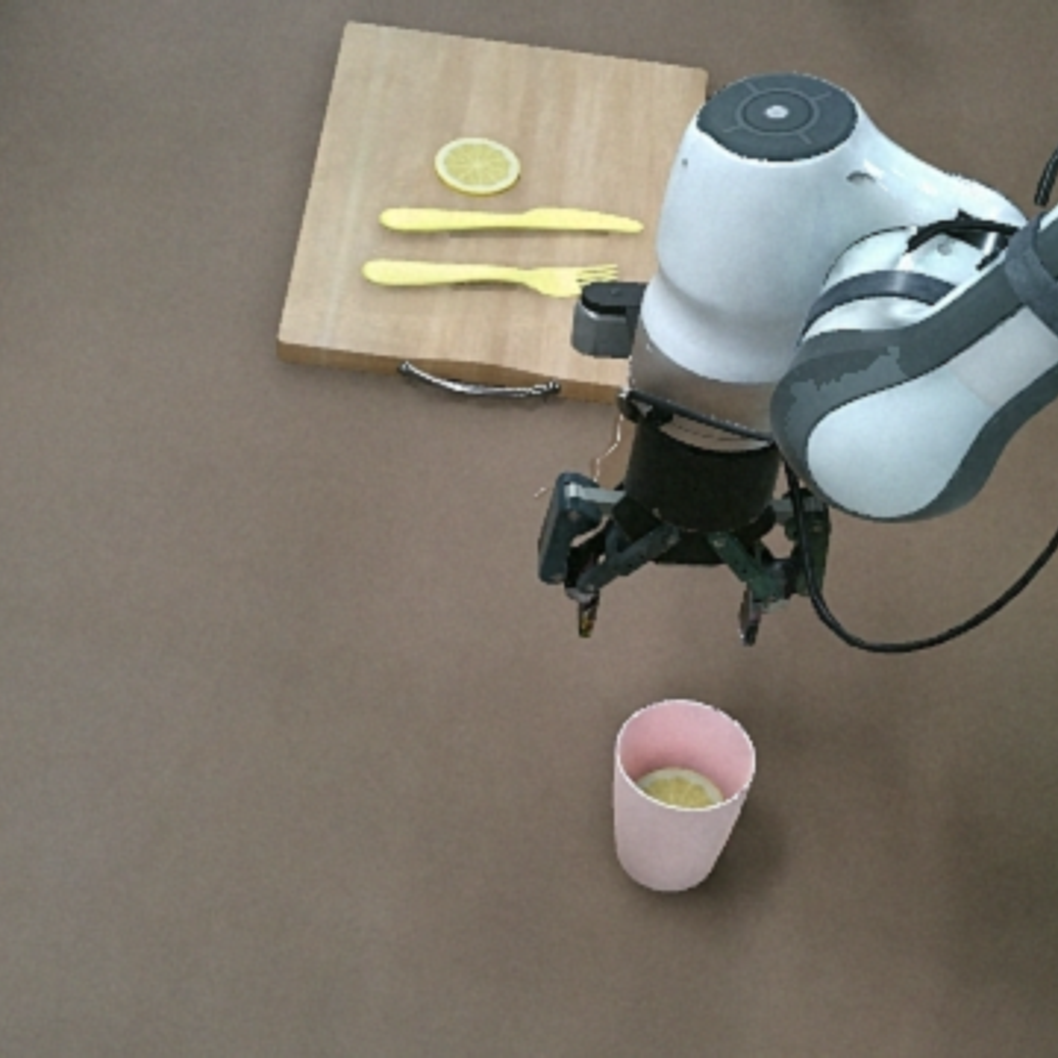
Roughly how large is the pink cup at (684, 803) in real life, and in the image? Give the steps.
True size ≈ 10.4 cm
Edge pixels: (684, 699), (684, 890)
Apparent size = 890 - 699 = 191 px
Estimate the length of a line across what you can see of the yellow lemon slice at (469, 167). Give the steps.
True size ≈ 5.7 cm
Edge pixels: (434, 167), (520, 167)
Apparent size = 520 - 434 = 86 px
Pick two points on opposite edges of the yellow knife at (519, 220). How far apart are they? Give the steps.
True size ≈ 16.5 cm
Edge pixels: (379, 220), (628, 220)
Apparent size = 628 - 379 = 249 px
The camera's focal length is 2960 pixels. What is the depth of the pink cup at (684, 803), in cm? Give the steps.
Depth = focal length · true size / apparent size = 2960 · 10.4 / 191 = 161.2 cm
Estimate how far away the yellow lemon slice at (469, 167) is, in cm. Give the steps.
Depth = focal length · true size / apparent size = 2960 · 5.7 / 86 = 196.2 cm
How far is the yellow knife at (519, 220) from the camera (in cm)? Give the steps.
Depth = focal length · true size / apparent size = 2960 · 16.5 / 249 = 196.1 cm
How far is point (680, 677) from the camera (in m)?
1.713
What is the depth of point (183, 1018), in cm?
151.6
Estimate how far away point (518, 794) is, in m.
1.640
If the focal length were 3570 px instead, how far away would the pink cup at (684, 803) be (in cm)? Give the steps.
Depth = focal length · true size / apparent size = 3570 · 10.4 / 191 = 194.4 cm
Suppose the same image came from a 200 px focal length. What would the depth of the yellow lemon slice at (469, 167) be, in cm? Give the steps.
Depth = focal length · true size / apparent size = 200 · 5.7 / 86 = 13.3 cm
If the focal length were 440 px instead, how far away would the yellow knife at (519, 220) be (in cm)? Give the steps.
Depth = focal length · true size / apparent size = 440 · 16.5 / 249 = 29.2 cm
